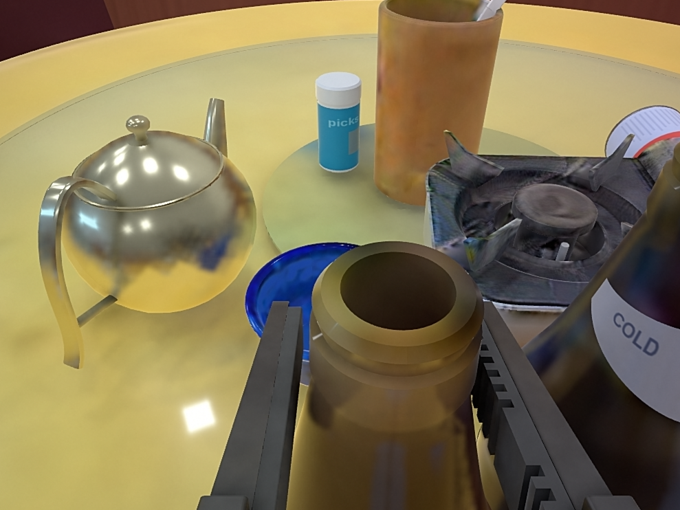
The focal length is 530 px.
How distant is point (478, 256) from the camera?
30.1 centimetres

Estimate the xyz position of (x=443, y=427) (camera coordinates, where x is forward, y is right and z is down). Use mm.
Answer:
(86, 17, 28)

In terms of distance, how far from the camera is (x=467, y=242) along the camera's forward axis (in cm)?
28.5

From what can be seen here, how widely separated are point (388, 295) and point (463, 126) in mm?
382

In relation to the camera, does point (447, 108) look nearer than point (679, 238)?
No

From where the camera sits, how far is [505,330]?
106 millimetres

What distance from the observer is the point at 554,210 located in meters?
0.34

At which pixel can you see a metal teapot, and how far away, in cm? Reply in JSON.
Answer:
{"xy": [147, 245], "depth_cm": 31.8}

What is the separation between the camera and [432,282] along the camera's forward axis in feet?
0.30

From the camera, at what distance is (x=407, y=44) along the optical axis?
409 millimetres

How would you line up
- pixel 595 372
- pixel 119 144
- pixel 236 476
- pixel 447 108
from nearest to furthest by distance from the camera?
pixel 236 476, pixel 595 372, pixel 119 144, pixel 447 108

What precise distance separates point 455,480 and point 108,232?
27.9 centimetres

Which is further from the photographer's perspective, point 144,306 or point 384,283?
point 144,306

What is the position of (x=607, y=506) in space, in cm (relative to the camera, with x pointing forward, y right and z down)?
(6.3, 3.2, 3.0)

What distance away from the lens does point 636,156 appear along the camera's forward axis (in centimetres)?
42.8

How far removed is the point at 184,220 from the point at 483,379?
0.858 feet

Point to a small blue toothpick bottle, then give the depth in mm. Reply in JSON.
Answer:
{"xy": [343, 117], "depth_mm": 501}

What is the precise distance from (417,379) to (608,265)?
0.09 meters

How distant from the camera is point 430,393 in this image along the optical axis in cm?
7.8
